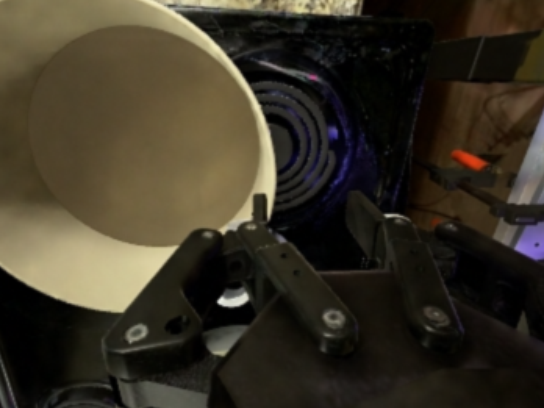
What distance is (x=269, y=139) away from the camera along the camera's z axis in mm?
192

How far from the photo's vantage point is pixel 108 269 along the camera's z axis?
0.934 feet

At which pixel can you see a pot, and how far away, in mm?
(88, 128), 264 mm

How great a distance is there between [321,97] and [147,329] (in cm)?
29.3

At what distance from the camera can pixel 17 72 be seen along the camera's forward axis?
21.9 cm

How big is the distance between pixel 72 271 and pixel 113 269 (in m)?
0.034

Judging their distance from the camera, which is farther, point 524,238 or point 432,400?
point 524,238

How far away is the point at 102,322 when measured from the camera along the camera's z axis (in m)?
0.424

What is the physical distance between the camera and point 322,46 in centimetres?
27.4

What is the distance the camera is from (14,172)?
0.255 meters

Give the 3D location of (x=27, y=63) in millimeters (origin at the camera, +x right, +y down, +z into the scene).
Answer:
(-202, -119, 219)

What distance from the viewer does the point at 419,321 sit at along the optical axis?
0.075 m

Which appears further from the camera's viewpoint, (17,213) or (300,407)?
(17,213)

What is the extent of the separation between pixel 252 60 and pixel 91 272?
257 mm

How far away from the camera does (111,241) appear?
312 millimetres

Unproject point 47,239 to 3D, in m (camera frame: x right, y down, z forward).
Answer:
(-0.211, 0.030, 0.269)

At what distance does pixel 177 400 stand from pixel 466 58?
714 millimetres
